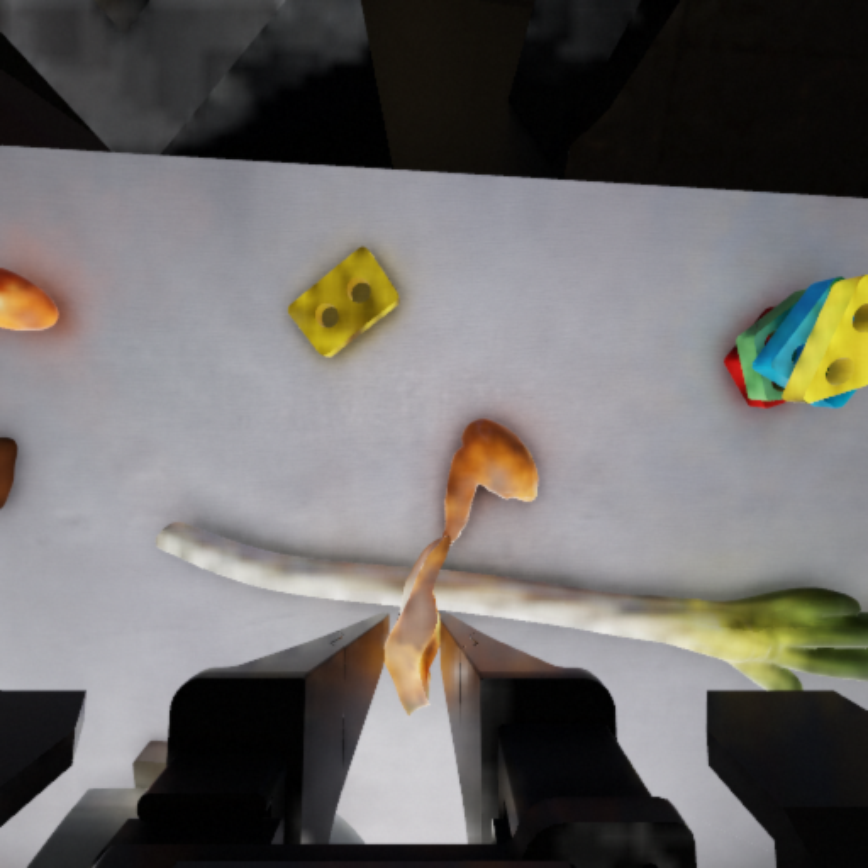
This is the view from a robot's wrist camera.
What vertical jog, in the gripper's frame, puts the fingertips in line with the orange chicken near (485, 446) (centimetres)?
Up 8.0 cm.
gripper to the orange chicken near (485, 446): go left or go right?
Right.
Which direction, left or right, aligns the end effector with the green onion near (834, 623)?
Right.
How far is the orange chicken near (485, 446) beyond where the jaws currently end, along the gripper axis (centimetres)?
Approximately 0.6 cm.
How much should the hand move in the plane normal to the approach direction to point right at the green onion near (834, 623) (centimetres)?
Right 24.4 cm; down 2.3 cm.
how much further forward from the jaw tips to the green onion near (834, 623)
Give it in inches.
Approximately 1.5 in.
